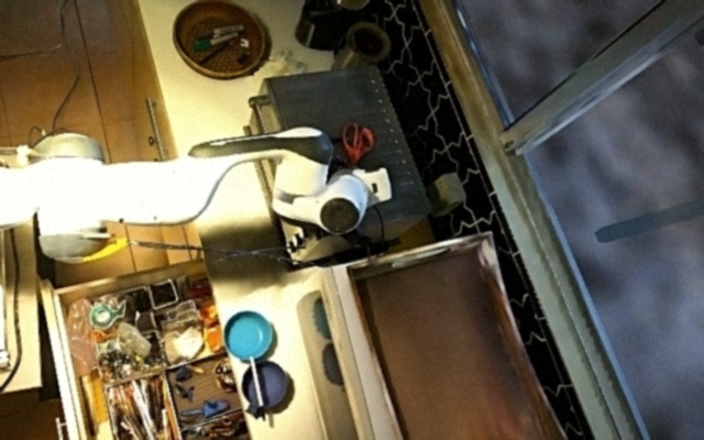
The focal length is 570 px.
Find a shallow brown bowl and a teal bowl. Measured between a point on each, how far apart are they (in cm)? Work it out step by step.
Shallow brown bowl: at (216, 9), depth ~ 164.8 cm
Teal bowl: at (252, 332), depth ~ 140.2 cm
Offset in the image plane ~ 89.4 cm
Depth offset = 164.8 - 140.2 = 24.6 cm
Distance = sqrt(offset in the image plane**2 + depth offset**2) = sqrt(89.4**2 + 24.6**2) = 92.7 cm
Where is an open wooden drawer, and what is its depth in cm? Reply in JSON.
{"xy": [53, 305], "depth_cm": 132.6}
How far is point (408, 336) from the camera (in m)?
1.207
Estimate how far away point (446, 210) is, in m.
1.539
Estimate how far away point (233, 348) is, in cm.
137.4
